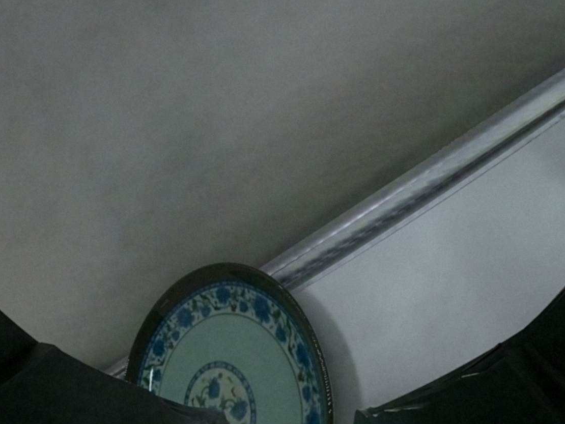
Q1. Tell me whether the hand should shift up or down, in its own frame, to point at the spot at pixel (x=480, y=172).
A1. up

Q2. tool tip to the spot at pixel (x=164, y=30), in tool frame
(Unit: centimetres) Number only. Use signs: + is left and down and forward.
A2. [5, -11, 5]

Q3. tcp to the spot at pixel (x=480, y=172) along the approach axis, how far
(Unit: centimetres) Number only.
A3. 9

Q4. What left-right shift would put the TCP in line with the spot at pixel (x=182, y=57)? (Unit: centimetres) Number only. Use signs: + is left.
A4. 5

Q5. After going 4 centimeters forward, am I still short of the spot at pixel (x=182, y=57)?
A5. Yes.

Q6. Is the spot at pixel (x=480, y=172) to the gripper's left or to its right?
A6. right

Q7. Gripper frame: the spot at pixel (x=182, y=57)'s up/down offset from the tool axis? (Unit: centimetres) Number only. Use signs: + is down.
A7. -10

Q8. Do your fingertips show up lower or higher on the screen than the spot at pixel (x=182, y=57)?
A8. Lower.

